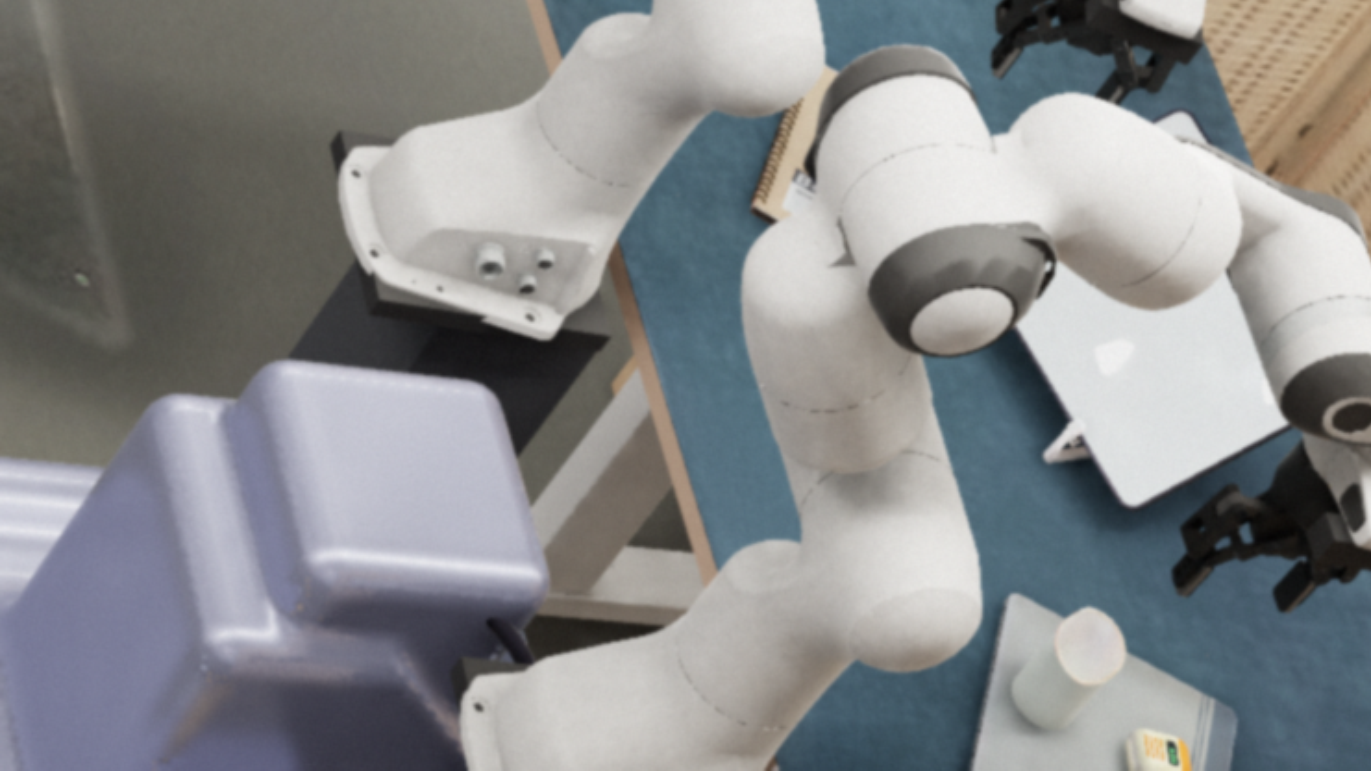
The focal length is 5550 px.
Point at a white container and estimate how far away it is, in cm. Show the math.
Pixel: (1086, 648)
Edge pixels: (1025, 715), (1113, 622)
Size in the image = √((1113 − 1025)² + (715 − 622)²) = 128 px
True size ≈ 9.8 cm
Depth = focal length × true size ÷ size in the image = 5550 × 9.8 ÷ 128 = 424.9 cm
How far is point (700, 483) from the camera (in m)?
4.261
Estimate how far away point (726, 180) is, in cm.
452.9
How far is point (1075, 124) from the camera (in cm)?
356.2
